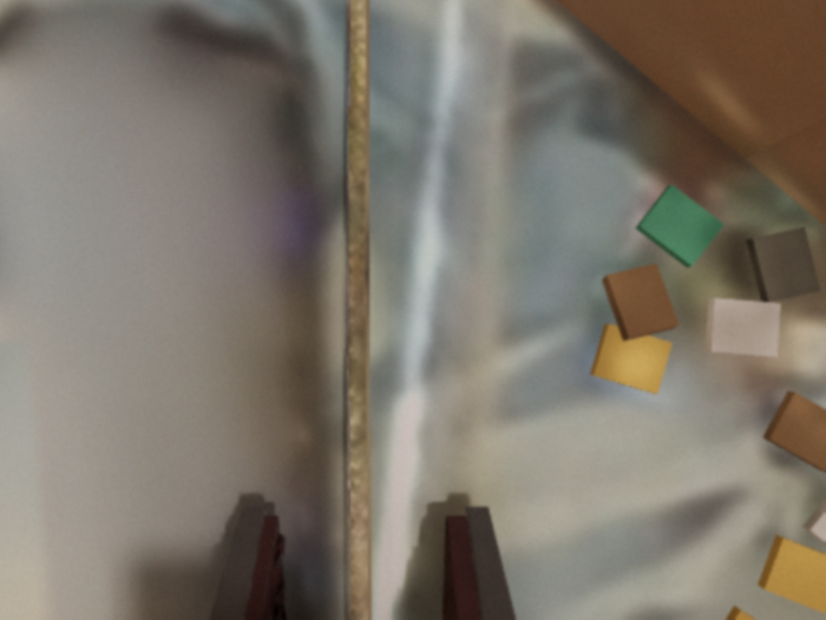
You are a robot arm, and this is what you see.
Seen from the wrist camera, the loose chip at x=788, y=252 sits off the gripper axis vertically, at 4 cm up.
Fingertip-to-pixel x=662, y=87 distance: 9 cm.
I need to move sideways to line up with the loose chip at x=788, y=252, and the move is 7 cm right.
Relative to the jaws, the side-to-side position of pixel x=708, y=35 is 5 cm right.
